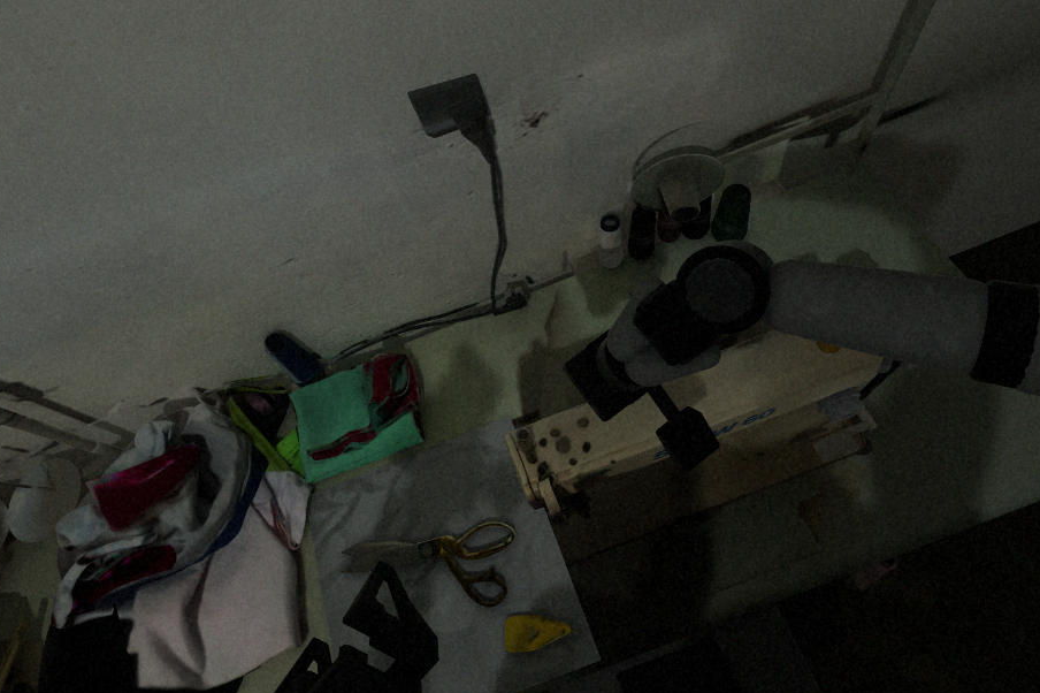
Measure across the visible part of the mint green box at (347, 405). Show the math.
Real size ~ 14.8 cm
Opposite edges: (336, 373), (369, 463)
Size in the image = sqrt((369 - 336)**2 + (463 - 373)**2) = 96 px
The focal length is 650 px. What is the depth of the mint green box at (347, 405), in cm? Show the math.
Distance = focal length * real size / size in the image = 650 * 14.8 / 96 = 100.2 cm
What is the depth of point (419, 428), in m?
0.98
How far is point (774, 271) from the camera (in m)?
0.46
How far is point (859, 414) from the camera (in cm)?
80.8
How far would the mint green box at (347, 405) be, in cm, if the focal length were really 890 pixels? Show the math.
Distance = focal length * real size / size in the image = 890 * 14.8 / 96 = 137.2 cm
